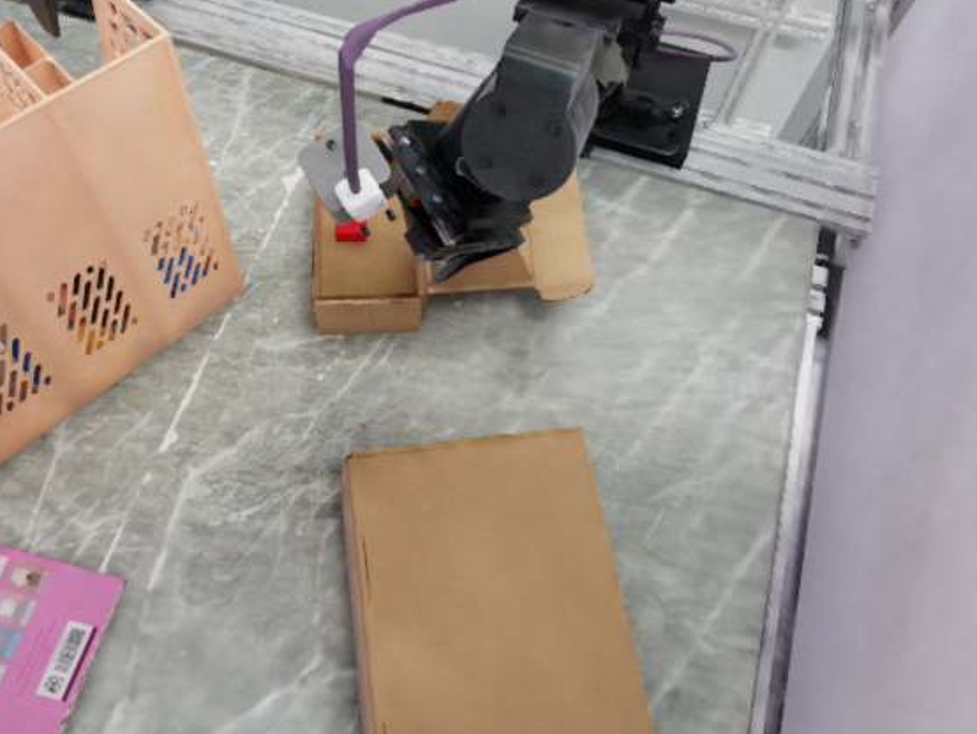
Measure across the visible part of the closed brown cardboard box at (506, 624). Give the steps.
Real span ≈ 19.3 cm
Opposite edges: (354, 647), (625, 607)
Span in the image = √((625 − 354)² + (647 − 607)²) = 274 px
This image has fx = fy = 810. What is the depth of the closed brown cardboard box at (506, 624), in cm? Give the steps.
Distance from the camera = focal length × real span ÷ span in the image = 810 × 19.3 ÷ 274 = 57.1 cm
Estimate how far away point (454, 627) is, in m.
0.560
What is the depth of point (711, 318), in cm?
74.9
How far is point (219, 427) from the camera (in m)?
0.681
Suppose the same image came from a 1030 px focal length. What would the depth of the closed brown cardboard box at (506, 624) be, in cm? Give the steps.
Distance from the camera = focal length × real span ÷ span in the image = 1030 × 19.3 ÷ 274 = 72.6 cm
